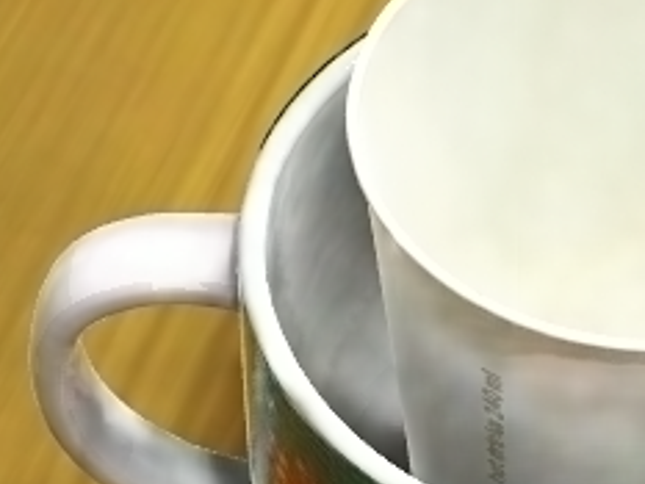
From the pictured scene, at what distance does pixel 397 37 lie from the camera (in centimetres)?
59.0

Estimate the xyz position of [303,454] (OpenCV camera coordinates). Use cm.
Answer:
(-0.3, 3.3, 58.2)

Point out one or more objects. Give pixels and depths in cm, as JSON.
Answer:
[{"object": "white cup", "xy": [588, 161], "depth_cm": 63.5}]

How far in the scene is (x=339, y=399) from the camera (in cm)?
66.2

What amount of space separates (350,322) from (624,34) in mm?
79

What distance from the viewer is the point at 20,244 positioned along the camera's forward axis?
806 mm

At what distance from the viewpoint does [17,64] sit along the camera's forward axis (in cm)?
83.8

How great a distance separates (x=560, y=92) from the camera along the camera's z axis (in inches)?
24.56

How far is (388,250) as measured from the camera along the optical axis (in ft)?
1.872

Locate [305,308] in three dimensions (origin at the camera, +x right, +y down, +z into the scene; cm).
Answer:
(-0.3, 1.1, 64.4)

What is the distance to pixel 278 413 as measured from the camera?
58.4 centimetres

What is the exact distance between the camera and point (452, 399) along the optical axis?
0.582m
